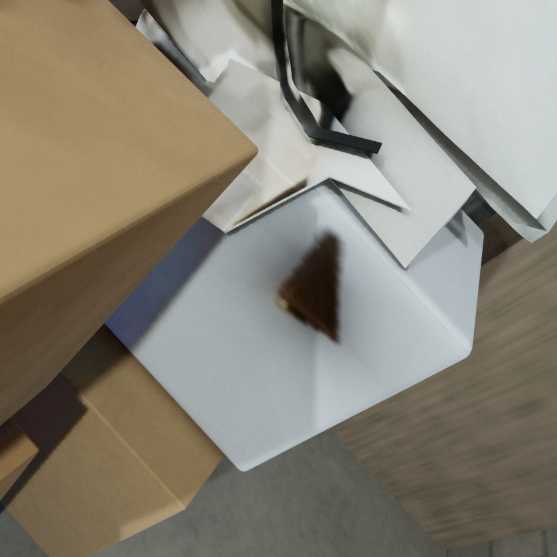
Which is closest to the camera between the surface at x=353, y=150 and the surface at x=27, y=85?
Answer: Between the surface at x=27, y=85 and the surface at x=353, y=150, the nearer to the camera turns out to be the surface at x=27, y=85.
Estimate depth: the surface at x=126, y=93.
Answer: The photo places the surface at x=126, y=93 at a depth of 201 mm.
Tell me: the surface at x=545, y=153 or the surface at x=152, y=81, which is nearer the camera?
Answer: Looking at the surface at x=545, y=153 and the surface at x=152, y=81, the camera sits closer to the surface at x=152, y=81.
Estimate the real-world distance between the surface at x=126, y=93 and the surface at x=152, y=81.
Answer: The straight-line distance between the surface at x=126, y=93 and the surface at x=152, y=81 is 27 mm.
